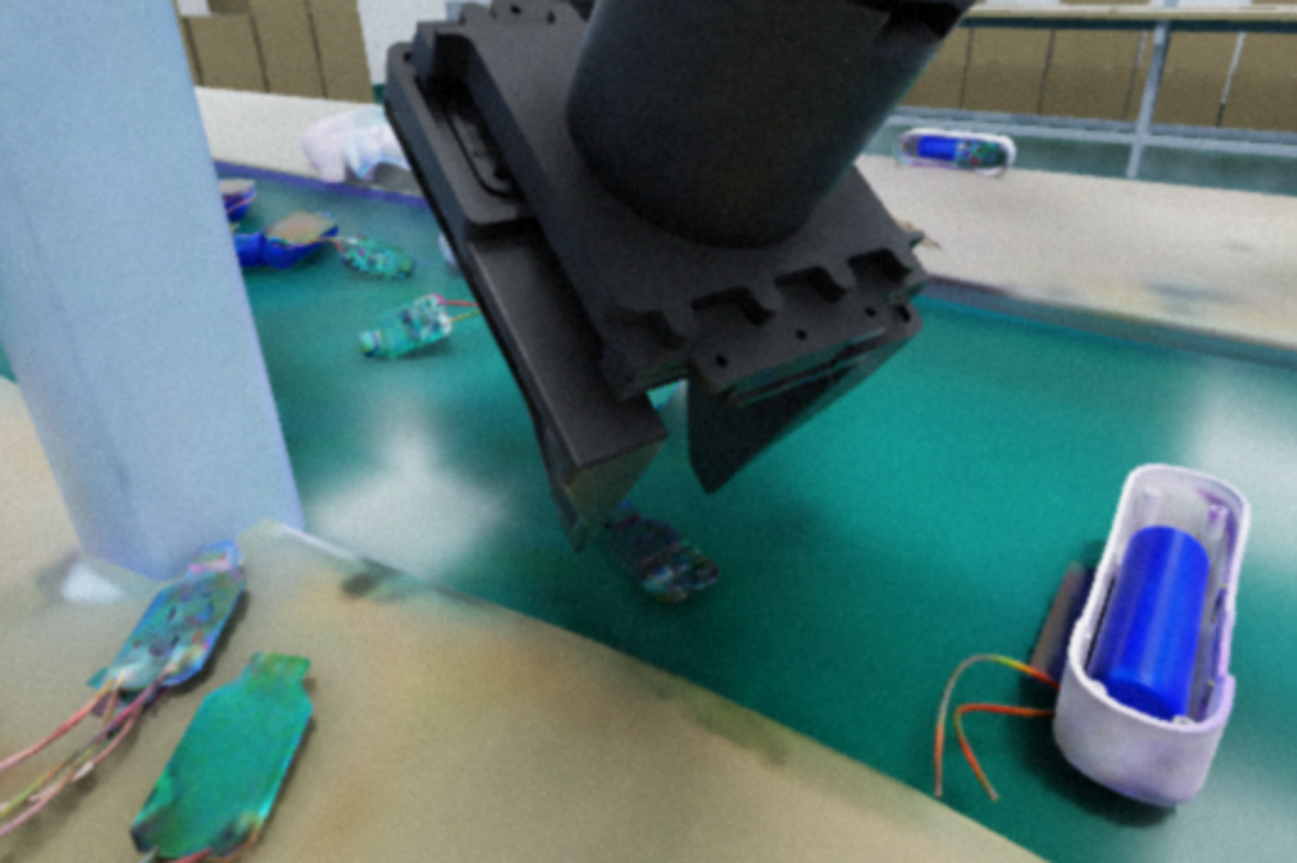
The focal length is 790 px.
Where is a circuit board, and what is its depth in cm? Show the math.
Location: (666, 551)
Endpoints: (633, 576), (677, 532)
Apparent span = √((677 - 633)² + (576 - 532)²) = 62 px
Actual span ≈ 1.8 cm
Depth = focal length · actual span / apparent span = 790 · 1.8 / 62 = 22.9 cm
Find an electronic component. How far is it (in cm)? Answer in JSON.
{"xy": [235, 800], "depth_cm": 14.3}
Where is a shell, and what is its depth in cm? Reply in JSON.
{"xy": [1147, 765], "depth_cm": 14.2}
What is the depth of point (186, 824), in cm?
13.8
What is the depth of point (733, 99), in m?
0.122
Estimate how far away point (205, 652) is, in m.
0.174
